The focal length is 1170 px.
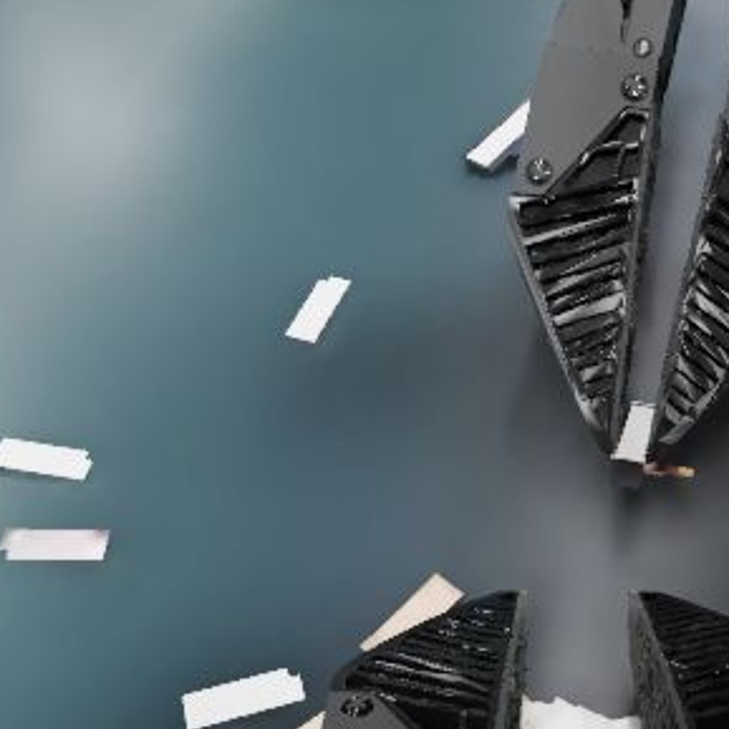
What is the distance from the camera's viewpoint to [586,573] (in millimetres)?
245

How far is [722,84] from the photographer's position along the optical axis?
0.358 metres

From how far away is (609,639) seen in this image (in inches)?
9.20

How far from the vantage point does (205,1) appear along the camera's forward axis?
16.22 inches

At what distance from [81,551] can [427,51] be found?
20.1 centimetres

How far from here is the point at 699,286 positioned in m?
0.225

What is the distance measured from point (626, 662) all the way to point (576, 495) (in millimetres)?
43

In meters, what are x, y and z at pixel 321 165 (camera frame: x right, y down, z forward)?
(-0.011, -0.056, 0.348)

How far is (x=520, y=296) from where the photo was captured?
304mm

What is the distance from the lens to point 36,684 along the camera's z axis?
24.3 cm

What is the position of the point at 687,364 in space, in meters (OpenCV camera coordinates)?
(0.064, 0.000, 0.228)

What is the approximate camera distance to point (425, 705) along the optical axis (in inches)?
6.53

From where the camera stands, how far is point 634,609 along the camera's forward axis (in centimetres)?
20.3

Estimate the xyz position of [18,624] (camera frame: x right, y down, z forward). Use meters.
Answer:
(-0.071, 0.054, 0.253)

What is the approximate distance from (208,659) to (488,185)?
0.160 m
